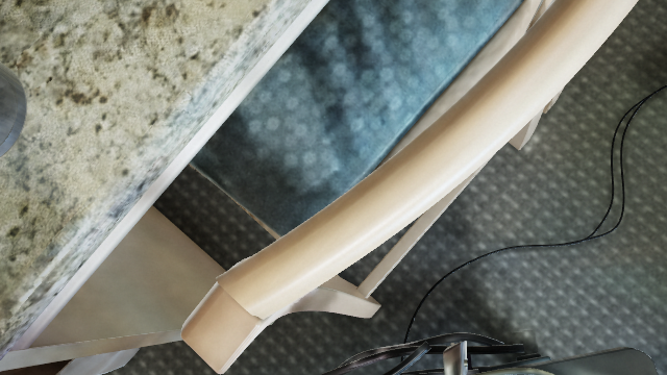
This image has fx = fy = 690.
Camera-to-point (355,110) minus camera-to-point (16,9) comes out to 30.6 centimeters.
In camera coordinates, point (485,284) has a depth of 131.4 centimeters.
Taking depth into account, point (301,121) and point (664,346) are 89.5 centimeters apart.
